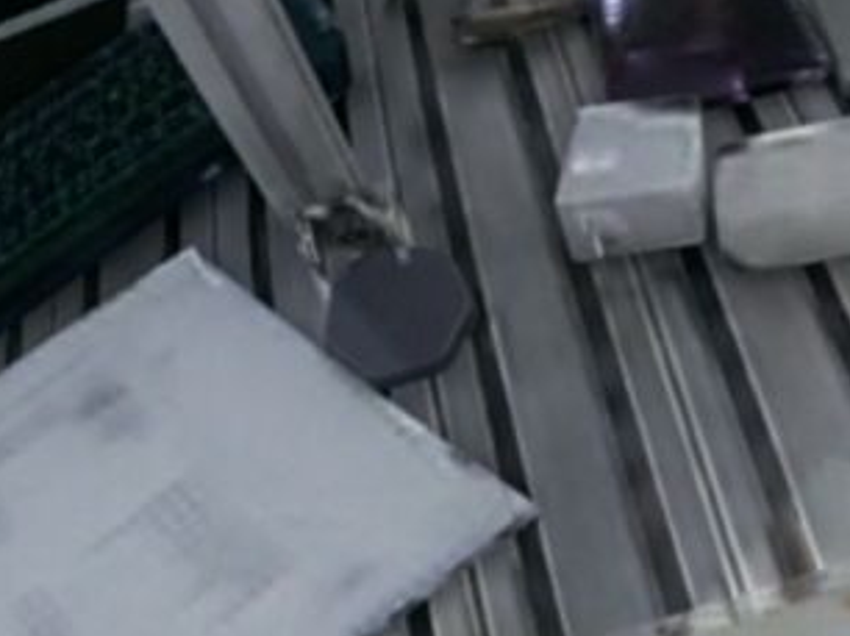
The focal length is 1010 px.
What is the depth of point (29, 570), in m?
0.327
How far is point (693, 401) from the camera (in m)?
0.329
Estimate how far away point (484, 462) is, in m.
0.329
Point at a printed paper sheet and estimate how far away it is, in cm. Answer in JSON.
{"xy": [12, 601], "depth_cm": 32.2}
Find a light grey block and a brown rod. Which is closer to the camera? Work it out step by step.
Light grey block: at (626, 148), depth: about 34.0 cm
Brown rod: at (576, 6), depth: about 42.0 cm
Depths: 34.0 < 42.0
Closer to the camera: light grey block
